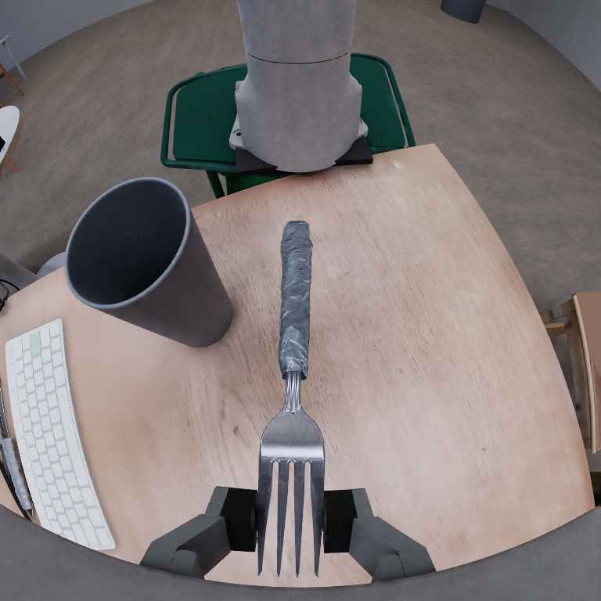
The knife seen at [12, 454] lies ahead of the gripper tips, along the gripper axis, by thirteen centimetres.
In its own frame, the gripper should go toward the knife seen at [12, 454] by thirty-six centimetres left and thirteen centimetres down.
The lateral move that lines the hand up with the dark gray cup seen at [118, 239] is thirteen centimetres left.
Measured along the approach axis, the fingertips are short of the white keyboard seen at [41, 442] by fourteen centimetres.
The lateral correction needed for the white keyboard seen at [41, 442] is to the left.
